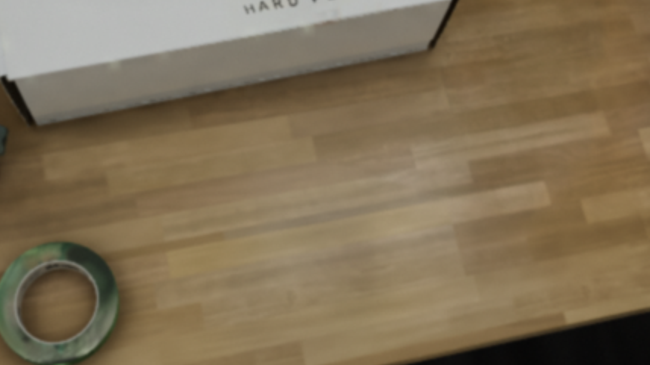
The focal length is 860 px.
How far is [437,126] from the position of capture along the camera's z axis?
0.889 m

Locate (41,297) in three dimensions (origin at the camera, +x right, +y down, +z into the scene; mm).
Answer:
(-258, 105, 795)

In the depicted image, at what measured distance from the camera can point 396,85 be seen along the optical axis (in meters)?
0.898

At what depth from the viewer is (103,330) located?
769 mm

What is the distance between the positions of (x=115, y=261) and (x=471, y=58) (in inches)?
16.64

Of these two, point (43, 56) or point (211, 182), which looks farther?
point (211, 182)

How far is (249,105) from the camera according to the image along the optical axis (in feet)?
2.867

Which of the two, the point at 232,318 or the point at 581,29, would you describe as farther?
the point at 581,29

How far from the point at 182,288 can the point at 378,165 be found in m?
0.228

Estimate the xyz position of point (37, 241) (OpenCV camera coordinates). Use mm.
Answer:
(-268, 55, 810)

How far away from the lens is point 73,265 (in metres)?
0.787

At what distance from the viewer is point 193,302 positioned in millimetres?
808

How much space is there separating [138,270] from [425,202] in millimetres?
286

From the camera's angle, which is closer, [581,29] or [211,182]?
[211,182]

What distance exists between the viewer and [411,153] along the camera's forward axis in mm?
877

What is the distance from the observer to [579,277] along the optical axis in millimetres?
855

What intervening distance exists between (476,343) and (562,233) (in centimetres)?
14.7
